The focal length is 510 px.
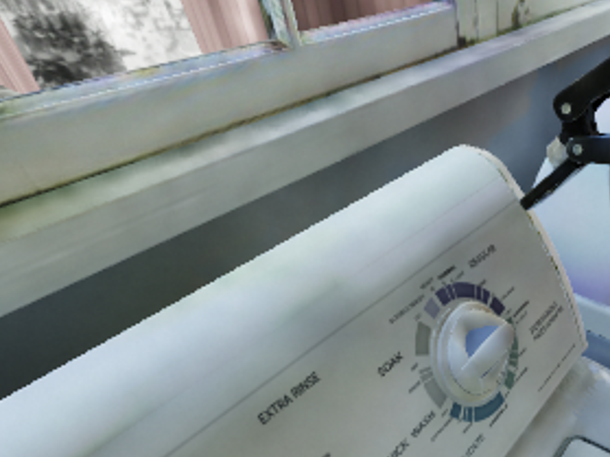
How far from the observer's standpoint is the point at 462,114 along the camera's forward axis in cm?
70.2

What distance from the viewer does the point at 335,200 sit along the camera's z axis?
0.61 meters

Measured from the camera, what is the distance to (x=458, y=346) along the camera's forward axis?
31.0cm

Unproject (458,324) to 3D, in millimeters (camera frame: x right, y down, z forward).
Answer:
(100, 61, 321)

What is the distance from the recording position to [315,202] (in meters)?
0.59

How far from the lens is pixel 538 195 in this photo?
0.805ft

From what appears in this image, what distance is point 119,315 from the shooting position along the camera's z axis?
0.50m

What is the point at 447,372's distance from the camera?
0.31 m

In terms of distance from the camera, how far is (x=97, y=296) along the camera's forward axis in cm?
48.6

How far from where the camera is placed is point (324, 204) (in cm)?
59.8
